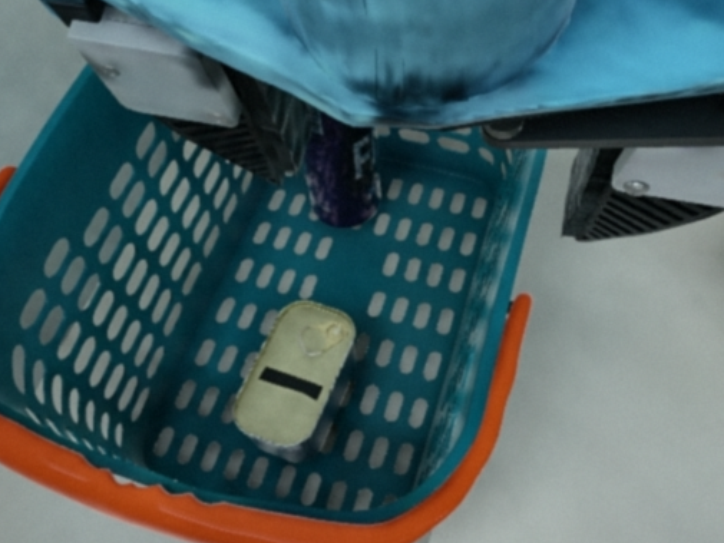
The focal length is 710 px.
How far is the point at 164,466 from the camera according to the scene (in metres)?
0.48

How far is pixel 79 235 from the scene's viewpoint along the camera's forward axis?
0.40 metres

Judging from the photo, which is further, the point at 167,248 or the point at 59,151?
the point at 167,248

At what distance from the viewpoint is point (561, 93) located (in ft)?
0.39

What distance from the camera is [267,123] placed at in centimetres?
19.8

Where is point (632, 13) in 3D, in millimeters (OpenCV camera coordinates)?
(48, -45, 126)

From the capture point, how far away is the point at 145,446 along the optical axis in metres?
0.49

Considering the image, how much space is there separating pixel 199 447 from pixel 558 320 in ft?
0.87

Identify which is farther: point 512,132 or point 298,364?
point 298,364

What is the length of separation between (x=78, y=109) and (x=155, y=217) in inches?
3.93

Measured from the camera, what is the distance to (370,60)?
115 mm

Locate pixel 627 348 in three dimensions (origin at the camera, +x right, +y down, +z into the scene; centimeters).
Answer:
(13.4, 3.9, 35.7)

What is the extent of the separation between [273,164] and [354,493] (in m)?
0.30

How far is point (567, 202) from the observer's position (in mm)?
218

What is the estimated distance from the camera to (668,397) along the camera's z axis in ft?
1.12

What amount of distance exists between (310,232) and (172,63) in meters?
0.42

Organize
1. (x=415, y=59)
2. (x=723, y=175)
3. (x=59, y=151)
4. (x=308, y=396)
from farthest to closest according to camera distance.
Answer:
(x=308, y=396) > (x=59, y=151) > (x=723, y=175) > (x=415, y=59)
